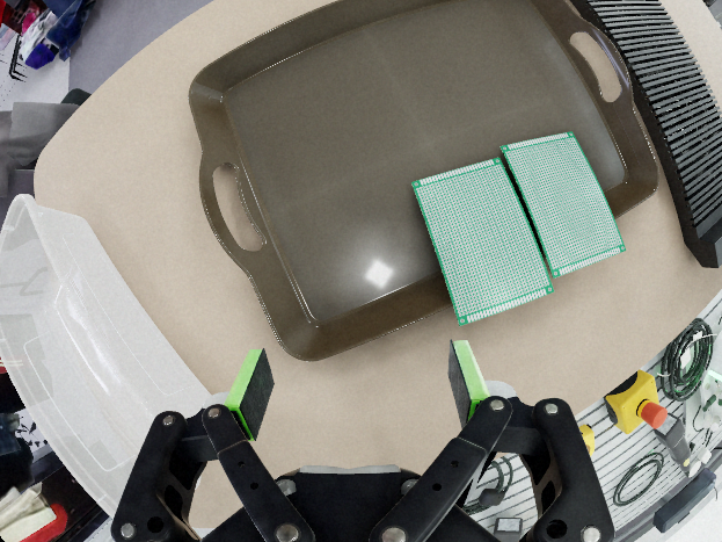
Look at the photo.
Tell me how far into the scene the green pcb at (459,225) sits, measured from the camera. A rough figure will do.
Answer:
24 centimeters
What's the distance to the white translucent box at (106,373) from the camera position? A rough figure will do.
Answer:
30 centimeters
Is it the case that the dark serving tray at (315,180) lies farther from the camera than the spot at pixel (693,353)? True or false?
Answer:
false
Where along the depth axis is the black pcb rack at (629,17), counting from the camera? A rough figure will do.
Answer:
19 centimeters
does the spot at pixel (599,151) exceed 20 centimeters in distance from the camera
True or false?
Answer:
true
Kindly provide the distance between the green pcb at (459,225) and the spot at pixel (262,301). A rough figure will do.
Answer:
16 centimeters
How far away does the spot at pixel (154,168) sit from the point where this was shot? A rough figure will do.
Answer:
27 centimeters
